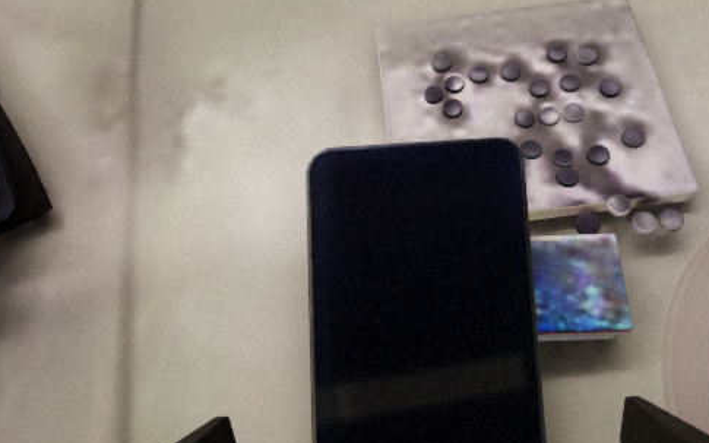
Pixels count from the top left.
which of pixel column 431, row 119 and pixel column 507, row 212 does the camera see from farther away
Pixel column 431, row 119
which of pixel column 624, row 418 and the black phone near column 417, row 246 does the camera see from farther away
The black phone near column 417, row 246
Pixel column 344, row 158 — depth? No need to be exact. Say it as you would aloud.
Sixteen centimetres
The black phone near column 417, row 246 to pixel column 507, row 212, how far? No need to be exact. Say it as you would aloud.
Three centimetres
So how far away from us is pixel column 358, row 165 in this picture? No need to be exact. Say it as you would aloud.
Sixteen centimetres
